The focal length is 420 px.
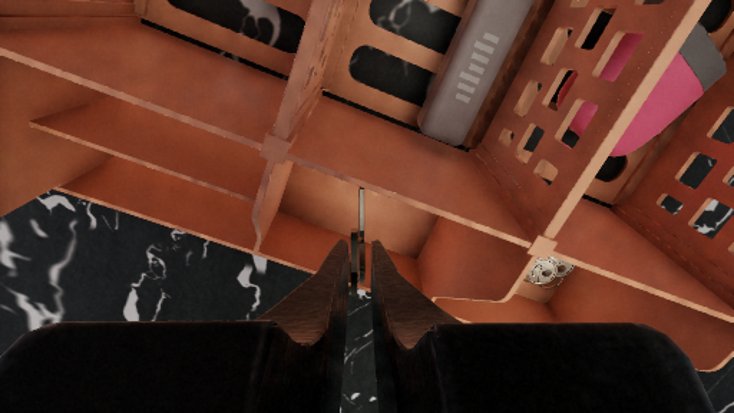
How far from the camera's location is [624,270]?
132 mm

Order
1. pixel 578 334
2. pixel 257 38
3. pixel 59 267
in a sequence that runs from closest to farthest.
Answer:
pixel 578 334 < pixel 257 38 < pixel 59 267

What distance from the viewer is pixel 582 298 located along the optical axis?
0.21 m

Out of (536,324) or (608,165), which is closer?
(536,324)

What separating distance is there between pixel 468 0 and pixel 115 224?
20.5 centimetres

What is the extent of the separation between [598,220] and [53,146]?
0.22 metres

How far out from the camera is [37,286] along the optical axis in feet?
0.78

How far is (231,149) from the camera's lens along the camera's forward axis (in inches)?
6.92

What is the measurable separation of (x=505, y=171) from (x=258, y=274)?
0.478 feet

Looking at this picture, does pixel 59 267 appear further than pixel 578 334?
Yes

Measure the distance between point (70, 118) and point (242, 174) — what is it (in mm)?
61

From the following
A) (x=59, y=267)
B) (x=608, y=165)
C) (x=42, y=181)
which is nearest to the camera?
(x=42, y=181)

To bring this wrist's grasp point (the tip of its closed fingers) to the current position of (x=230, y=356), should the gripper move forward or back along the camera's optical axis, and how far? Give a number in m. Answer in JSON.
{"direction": "back", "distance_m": 0.110}

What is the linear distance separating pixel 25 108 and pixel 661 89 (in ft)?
0.73

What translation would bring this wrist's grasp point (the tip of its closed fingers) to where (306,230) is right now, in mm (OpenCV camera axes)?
(-27, 2, 66)

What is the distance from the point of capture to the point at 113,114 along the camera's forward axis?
0.16m

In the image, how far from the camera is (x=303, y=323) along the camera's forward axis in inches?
2.95

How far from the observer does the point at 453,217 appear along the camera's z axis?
117 mm

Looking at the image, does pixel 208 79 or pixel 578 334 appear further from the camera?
pixel 208 79

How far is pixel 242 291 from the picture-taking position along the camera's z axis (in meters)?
0.24

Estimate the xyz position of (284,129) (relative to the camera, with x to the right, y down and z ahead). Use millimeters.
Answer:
(-21, -20, 107)

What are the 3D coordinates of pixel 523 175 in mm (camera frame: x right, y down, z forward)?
(54, -11, 144)

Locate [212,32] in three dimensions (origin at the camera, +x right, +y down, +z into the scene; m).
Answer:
(-0.065, -0.074, 0.176)

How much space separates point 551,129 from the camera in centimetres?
13.7

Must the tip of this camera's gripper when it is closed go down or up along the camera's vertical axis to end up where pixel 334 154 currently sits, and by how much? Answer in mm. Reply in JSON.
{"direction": "up", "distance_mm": 25}

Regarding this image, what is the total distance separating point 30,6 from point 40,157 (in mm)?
53

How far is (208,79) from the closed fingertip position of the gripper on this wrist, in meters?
0.07
